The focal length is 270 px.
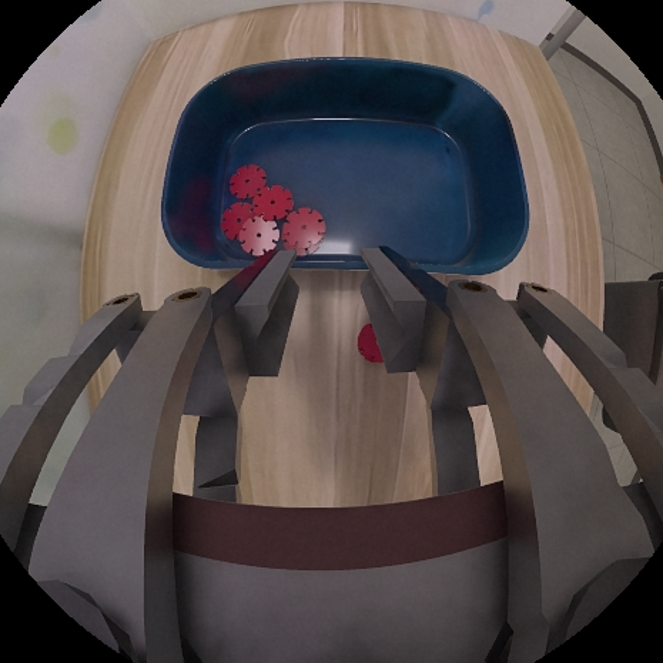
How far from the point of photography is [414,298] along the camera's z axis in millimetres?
58

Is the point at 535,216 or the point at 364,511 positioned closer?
the point at 364,511

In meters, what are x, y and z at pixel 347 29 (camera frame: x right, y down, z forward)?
(0.017, -0.348, 0.174)

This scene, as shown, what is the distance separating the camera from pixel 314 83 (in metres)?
0.148

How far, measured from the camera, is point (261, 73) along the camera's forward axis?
133 millimetres

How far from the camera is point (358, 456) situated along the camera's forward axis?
0.223m

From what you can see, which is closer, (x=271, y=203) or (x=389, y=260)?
(x=389, y=260)

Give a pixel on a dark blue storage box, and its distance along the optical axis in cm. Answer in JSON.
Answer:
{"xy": [394, 129], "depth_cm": 18.7}

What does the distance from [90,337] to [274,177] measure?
206mm

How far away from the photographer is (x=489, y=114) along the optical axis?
0.134 m

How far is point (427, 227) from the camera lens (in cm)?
19.6

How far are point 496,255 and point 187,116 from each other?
238 millimetres

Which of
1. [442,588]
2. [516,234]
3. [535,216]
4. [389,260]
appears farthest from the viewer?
[535,216]

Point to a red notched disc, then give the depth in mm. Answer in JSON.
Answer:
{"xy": [245, 210], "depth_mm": 198}

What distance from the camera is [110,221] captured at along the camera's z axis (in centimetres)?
20.9

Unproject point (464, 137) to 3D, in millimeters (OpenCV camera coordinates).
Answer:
(115, -167, 175)

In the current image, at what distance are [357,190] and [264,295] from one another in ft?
0.564

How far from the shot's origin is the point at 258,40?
0.588 feet

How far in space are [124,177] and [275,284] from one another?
0.295 metres
